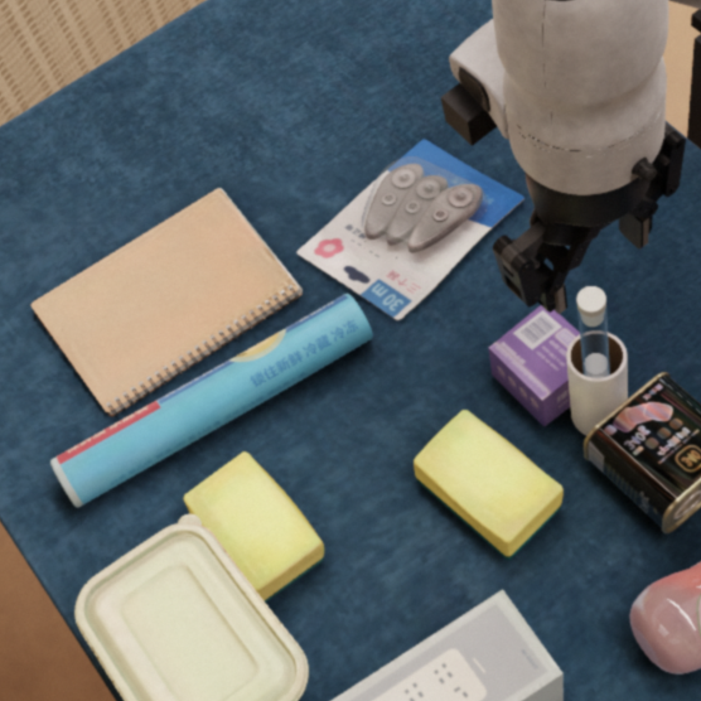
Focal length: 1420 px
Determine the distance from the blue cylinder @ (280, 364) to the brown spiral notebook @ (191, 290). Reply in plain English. The distance of the blue cylinder @ (280, 364) from the brown spiral notebook @ (191, 290) is about 5.6 in.
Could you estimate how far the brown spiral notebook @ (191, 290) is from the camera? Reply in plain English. Along the camera's viewing axis, the brown spiral notebook @ (191, 290) is 51.4 in out.
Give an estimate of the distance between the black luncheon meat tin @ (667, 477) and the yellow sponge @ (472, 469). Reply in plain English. A string stretched from the black luncheon meat tin @ (667, 477) to the yellow sponge @ (472, 469) would measure 6.1 in.
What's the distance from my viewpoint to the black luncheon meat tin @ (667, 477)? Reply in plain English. The camera is separated from the black luncheon meat tin @ (667, 477) by 43.2 in.
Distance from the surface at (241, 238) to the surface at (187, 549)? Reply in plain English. The surface at (187, 549) and the surface at (241, 238) sit about 13.3 in from each other.
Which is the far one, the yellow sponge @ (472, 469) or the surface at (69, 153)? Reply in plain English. Of the yellow sponge @ (472, 469) and the surface at (69, 153), the camera is farther from the surface at (69, 153).
